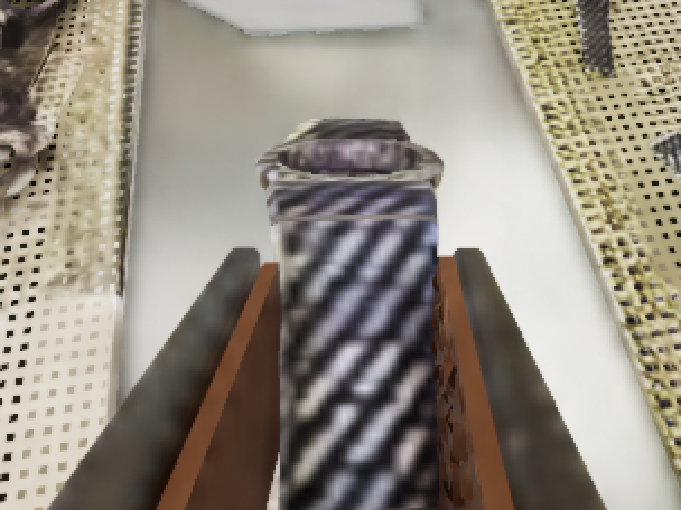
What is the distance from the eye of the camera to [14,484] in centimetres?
25.2

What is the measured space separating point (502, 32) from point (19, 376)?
0.295 metres

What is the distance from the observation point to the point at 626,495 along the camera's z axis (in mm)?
240

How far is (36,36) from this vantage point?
35.2 centimetres

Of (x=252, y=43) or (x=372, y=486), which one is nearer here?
(x=372, y=486)

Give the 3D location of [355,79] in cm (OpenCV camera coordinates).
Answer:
(0.8, -10.0, 34.7)

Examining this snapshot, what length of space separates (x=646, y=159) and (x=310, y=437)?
0.943ft

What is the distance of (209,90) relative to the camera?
1.145ft

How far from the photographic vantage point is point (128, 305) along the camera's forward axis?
0.291 meters

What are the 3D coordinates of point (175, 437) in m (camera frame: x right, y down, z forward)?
(-0.013, 0.014, 0.054)

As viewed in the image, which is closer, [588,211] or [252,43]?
[588,211]

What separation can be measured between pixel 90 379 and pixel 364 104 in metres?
0.187

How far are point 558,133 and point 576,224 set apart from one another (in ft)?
0.168

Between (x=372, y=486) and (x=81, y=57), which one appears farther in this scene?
(x=81, y=57)

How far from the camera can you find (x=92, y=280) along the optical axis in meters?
0.288

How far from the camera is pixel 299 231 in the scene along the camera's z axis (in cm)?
9.2

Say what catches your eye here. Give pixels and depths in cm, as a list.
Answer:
- dark watch strap [23,36]: 35.2 cm

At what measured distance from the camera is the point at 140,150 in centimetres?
33.2
